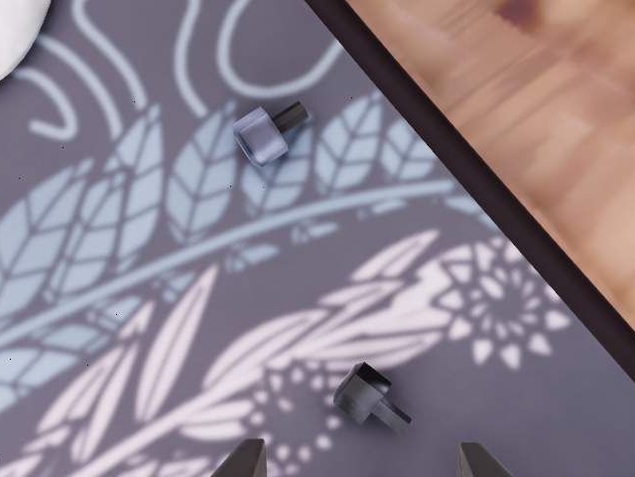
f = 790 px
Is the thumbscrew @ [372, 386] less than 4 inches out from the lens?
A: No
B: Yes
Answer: A: No
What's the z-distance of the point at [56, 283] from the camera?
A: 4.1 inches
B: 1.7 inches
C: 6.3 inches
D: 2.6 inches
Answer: C: 6.3 inches
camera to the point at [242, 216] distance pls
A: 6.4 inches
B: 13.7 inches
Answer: A: 6.4 inches
